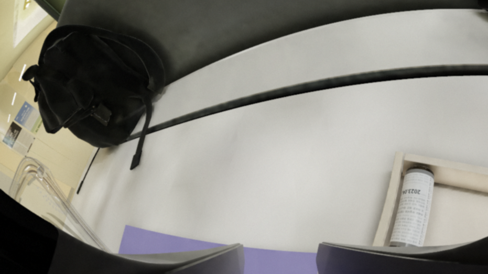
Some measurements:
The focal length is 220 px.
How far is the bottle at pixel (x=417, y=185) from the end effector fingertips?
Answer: 10 centimetres.
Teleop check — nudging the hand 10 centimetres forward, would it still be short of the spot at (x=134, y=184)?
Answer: Yes.
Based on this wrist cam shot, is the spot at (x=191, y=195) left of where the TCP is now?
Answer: Yes.
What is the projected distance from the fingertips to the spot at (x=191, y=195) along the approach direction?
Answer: 16 centimetres.
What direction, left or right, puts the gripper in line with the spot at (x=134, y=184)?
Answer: Left.
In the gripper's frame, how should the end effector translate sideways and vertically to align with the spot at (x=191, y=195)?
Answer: Left: 10 centimetres, then down: 8 centimetres.
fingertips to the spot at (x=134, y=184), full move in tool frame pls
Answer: Left: 26 centimetres, then down: 12 centimetres, then forward: 25 centimetres.
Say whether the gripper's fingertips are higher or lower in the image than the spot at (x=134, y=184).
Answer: Lower.
